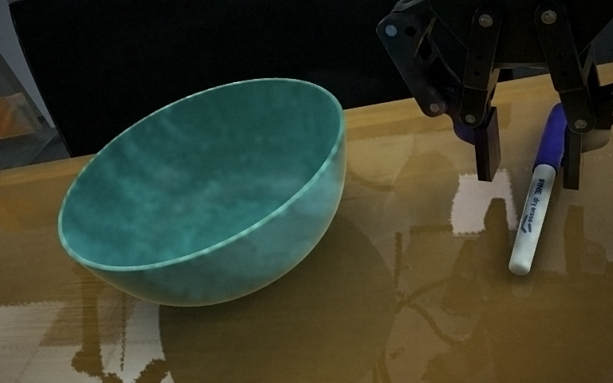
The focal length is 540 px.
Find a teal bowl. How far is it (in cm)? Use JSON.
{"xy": [147, 203], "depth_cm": 36.9}
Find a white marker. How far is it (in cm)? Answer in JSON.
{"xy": [543, 179], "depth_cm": 29.3}
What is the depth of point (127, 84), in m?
0.535
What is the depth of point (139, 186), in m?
0.369
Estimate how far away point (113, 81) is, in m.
0.532
